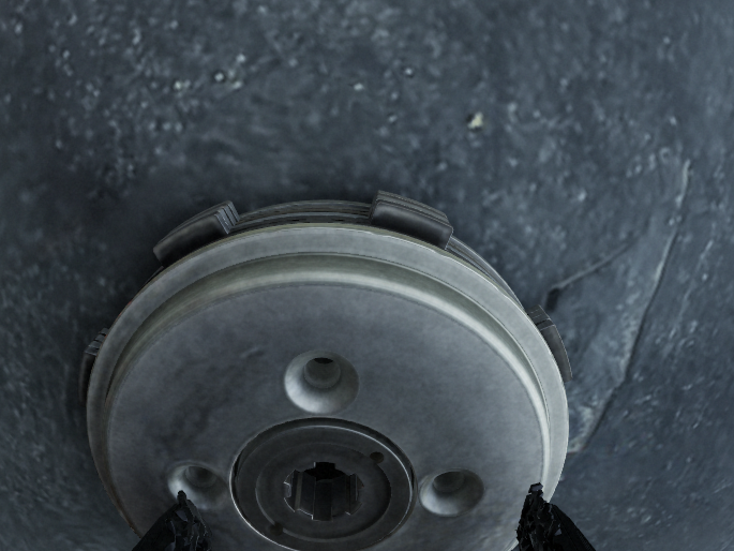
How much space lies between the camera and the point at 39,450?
143 mm

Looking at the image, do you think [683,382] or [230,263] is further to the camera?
[683,382]

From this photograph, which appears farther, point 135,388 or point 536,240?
point 536,240

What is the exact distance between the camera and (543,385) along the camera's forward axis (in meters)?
0.11

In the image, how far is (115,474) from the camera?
10.8 centimetres

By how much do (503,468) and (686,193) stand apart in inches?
3.15

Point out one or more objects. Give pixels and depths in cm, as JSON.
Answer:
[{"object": "silver pressure plate", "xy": [166, 382], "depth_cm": 10.0}]

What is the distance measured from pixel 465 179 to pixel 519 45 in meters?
0.03

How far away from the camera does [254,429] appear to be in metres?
0.10

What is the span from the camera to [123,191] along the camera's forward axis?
0.12 m

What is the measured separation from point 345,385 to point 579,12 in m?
0.09

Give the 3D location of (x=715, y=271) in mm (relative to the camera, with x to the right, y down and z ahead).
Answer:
(93, -2, 129)

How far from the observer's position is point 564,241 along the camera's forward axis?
0.410ft

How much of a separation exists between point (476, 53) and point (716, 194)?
0.234ft

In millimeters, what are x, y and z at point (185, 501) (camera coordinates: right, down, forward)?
(-34, 42, 95)

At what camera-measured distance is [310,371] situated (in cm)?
10.9

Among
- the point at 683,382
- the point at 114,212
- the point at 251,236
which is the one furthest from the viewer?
the point at 683,382

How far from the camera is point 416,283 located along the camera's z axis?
0.321 feet
